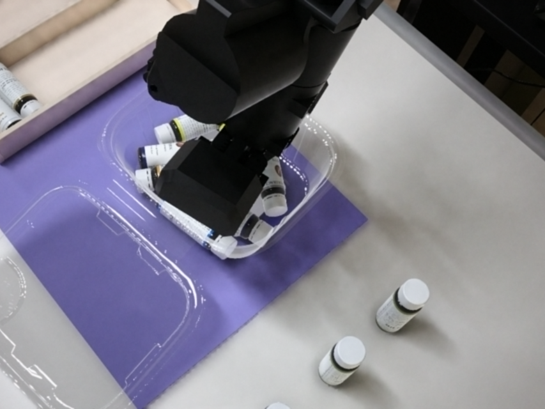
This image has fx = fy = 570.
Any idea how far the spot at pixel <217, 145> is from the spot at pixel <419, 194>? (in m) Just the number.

0.239

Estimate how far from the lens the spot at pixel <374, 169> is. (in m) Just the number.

0.561

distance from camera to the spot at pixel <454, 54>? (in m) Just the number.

0.789

